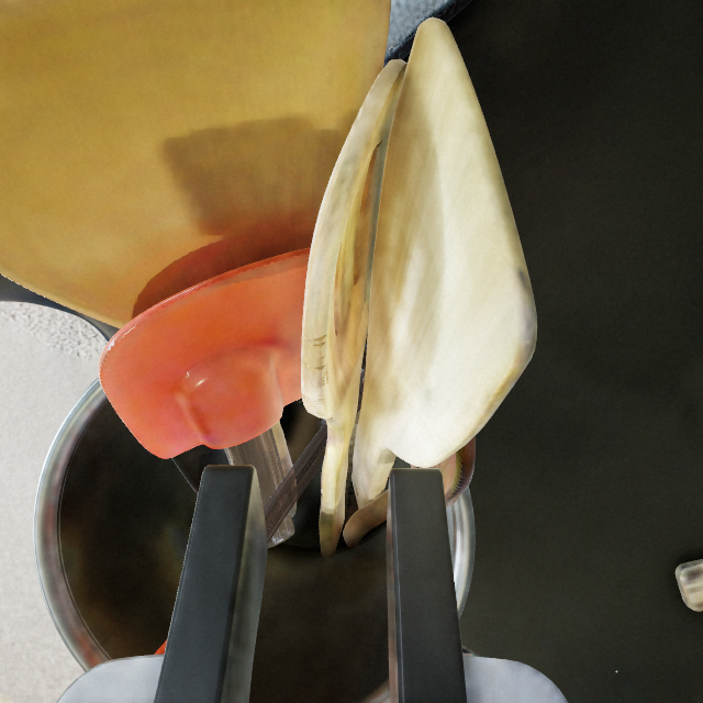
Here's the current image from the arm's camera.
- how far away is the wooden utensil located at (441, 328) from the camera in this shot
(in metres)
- About 0.115 m
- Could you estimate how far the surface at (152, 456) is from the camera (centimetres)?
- About 30.6 cm
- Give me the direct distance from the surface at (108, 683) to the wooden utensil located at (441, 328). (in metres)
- About 0.072 m
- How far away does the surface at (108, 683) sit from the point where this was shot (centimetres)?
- About 7.3 cm
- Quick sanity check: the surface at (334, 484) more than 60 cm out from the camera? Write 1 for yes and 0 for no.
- 0
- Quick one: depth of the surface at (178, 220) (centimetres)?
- About 14.5 cm
